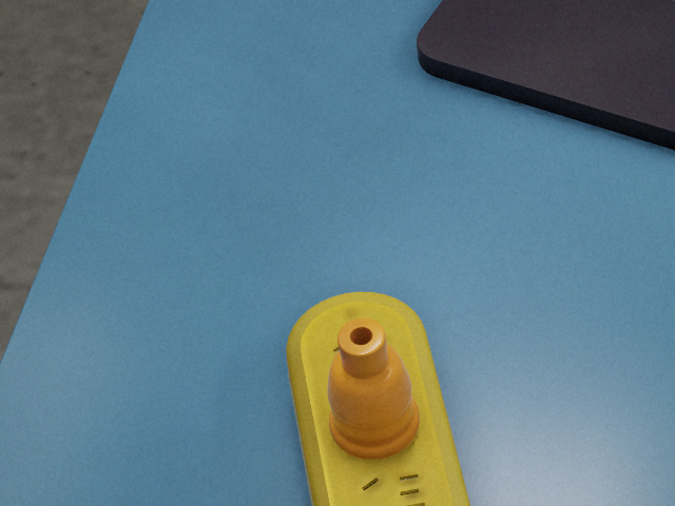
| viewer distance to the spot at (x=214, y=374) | 71.3 cm. |
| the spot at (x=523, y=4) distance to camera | 82.6 cm. |
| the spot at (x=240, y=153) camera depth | 79.7 cm. |
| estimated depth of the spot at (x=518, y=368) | 69.8 cm. |
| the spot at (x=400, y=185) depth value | 77.3 cm. |
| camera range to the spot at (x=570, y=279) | 72.6 cm. |
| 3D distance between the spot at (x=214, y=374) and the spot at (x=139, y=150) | 14.3 cm. |
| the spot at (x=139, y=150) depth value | 80.6 cm. |
